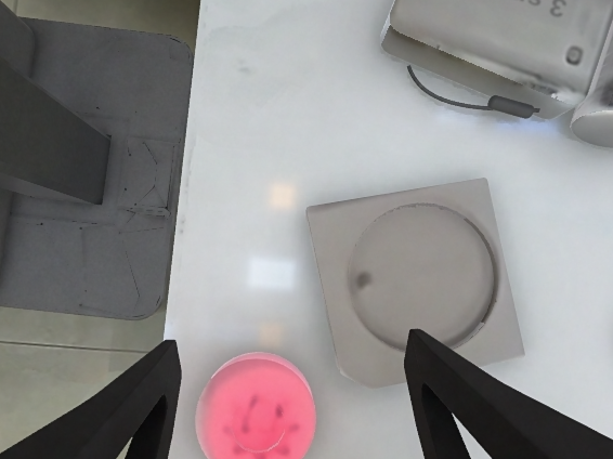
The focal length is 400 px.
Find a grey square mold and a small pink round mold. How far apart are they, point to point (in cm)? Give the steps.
Grey square mold: at (407, 286), depth ≈ 17.1 cm
Small pink round mold: at (260, 418), depth ≈ 16.4 cm
Difference in the image plane ≈ 8.2 cm
Depth difference = 17.1 - 16.4 = 0.7 cm
Distance = √(difference in the image plane² + depth difference²) = √(8.2² + 0.7²) = 8.2 cm
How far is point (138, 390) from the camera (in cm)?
8.5
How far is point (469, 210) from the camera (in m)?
0.170
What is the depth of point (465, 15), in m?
0.167
